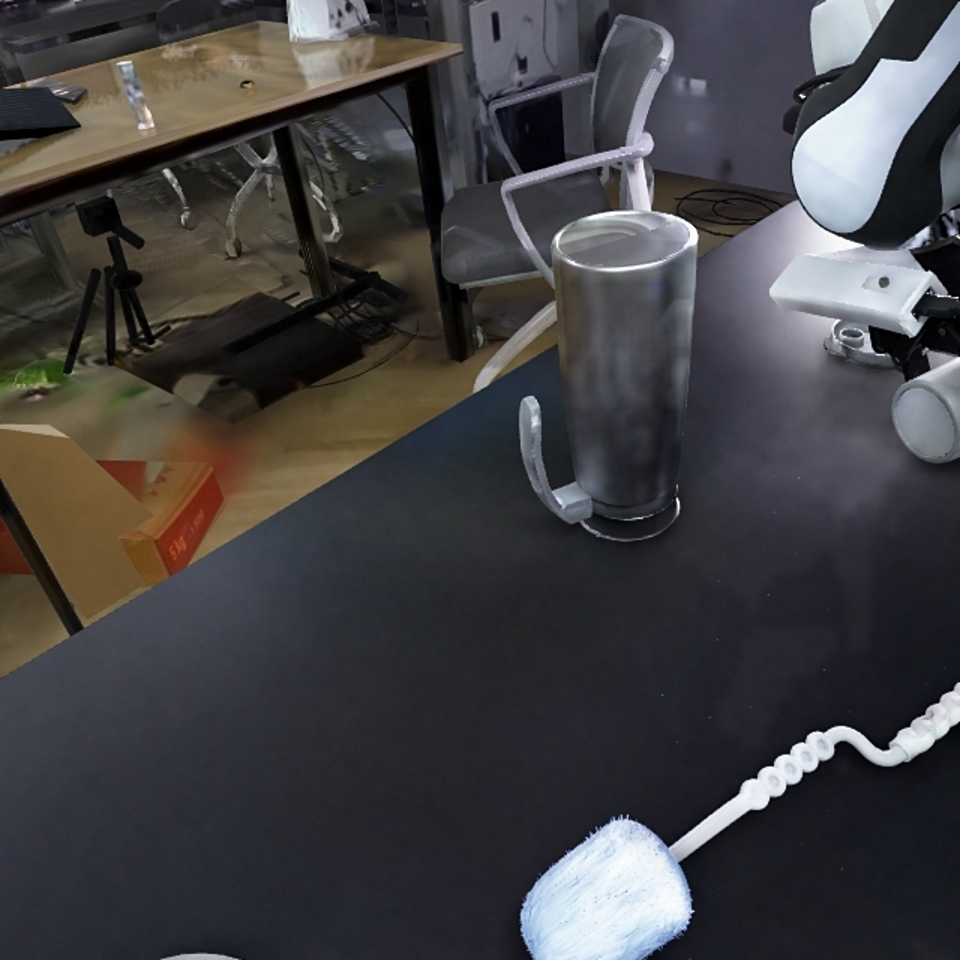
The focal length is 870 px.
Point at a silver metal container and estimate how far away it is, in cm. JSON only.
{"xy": [615, 257], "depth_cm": 54.3}
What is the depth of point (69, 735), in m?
0.586
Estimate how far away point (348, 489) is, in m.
0.768
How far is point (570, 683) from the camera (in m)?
0.573
